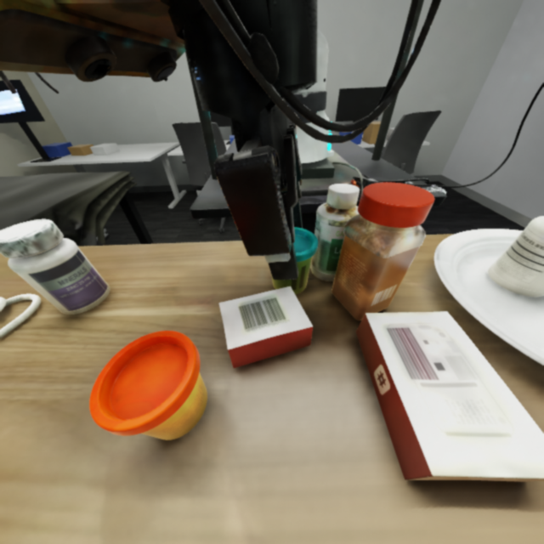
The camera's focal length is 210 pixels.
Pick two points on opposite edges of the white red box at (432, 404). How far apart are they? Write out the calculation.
Physical size ≈ 7.1 cm
Edges: (385, 420), (503, 380)
Size in the image = sqrt((503 - 385)^2 + (420 - 380)^2) = 125 px
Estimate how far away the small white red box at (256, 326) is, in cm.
15.9
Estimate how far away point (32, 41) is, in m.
0.08
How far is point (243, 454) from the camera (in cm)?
12.3
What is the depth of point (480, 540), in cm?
9.7
